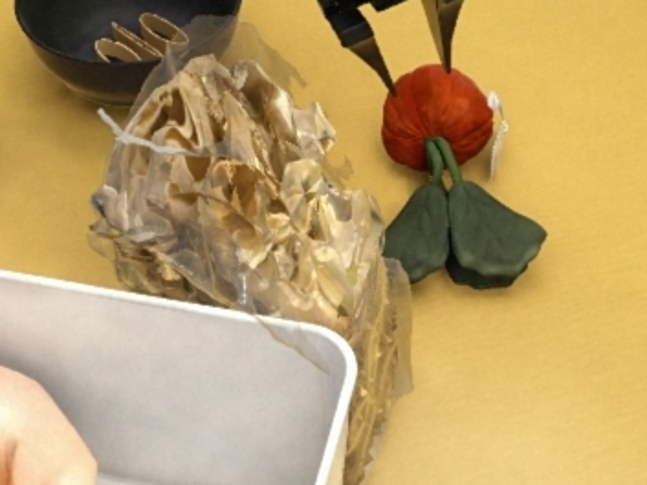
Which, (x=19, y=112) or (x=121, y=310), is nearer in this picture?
(x=121, y=310)

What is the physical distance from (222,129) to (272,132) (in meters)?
0.027

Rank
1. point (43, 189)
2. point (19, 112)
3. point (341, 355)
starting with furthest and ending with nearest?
point (19, 112) → point (43, 189) → point (341, 355)

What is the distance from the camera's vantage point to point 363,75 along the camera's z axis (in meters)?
0.985

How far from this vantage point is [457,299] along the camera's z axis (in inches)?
32.48

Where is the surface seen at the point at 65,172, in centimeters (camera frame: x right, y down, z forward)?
(-18.9, -5.1, 91.2)

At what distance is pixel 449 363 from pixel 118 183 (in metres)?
0.255

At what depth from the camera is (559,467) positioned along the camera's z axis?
2.407ft

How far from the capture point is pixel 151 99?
657 mm

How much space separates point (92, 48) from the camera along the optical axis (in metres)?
1.001

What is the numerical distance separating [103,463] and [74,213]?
224 millimetres

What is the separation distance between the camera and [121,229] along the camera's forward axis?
0.630 meters

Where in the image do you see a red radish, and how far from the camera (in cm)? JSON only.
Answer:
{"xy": [462, 218], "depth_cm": 83.5}

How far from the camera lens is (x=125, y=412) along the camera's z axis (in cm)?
68.5

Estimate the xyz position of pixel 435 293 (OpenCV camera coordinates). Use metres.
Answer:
(0.076, 0.035, 0.829)

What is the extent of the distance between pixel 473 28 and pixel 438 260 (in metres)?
0.295

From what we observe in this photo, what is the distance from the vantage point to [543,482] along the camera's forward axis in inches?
28.61
